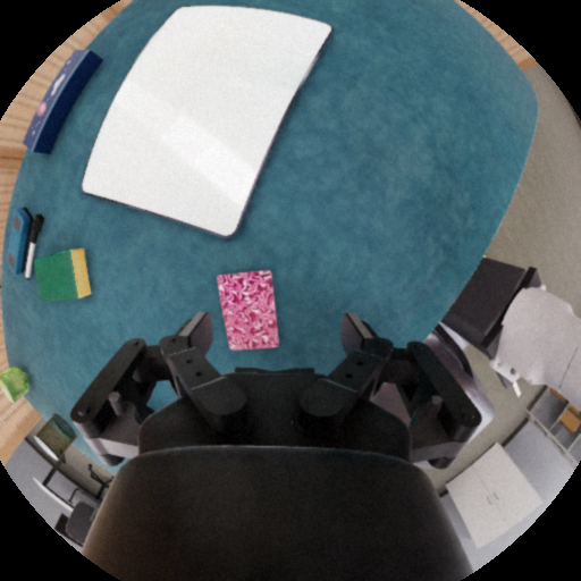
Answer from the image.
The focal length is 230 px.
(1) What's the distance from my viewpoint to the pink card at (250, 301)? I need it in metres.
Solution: 0.238 metres
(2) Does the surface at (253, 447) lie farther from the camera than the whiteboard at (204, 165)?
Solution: nope
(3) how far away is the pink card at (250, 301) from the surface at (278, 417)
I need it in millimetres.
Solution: 182 millimetres
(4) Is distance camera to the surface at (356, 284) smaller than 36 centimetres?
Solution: yep
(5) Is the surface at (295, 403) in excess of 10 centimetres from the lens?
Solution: nope
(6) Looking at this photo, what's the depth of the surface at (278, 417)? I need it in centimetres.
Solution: 6.1 centimetres
